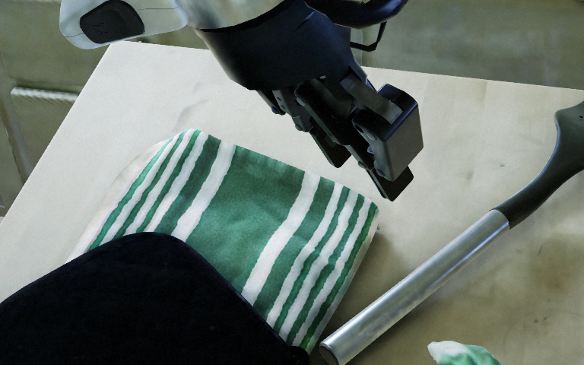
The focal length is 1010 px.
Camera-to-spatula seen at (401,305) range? The spatula seen at (401,305) sits about 0.630 m away.
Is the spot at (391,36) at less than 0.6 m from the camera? nope
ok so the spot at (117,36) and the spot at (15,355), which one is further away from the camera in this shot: It would be the spot at (15,355).
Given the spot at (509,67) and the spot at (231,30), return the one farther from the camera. It's the spot at (509,67).
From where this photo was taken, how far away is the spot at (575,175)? About 0.731 m from the camera.
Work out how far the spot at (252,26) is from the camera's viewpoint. That's 0.461 m.
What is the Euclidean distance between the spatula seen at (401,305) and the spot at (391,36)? Estimated: 0.727 m.
